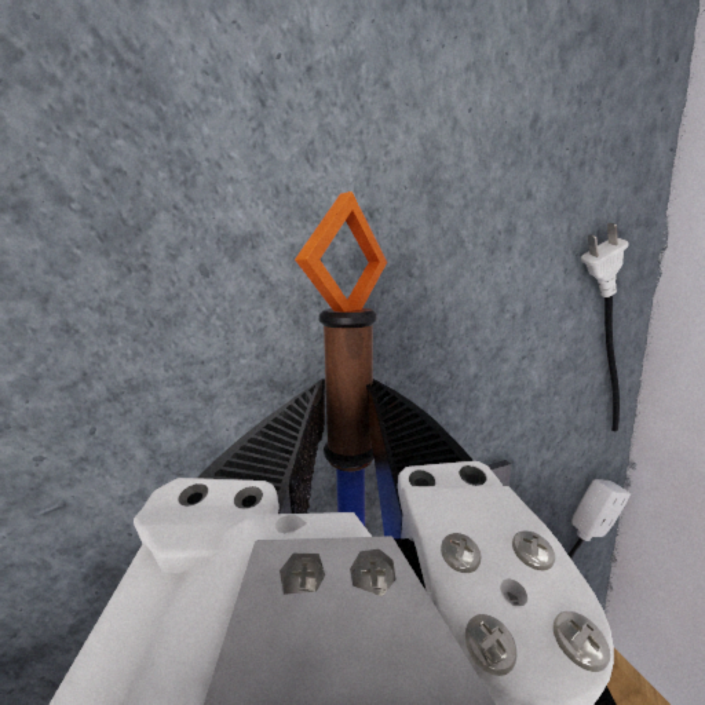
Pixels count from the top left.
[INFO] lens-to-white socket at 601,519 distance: 0.284 metres.
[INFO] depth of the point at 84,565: 0.160 metres.
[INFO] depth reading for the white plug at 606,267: 0.215 metres.
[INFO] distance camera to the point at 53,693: 0.172 metres.
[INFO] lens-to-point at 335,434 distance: 0.115 metres.
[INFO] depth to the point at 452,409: 0.217 metres.
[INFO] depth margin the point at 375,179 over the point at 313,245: 0.067 metres.
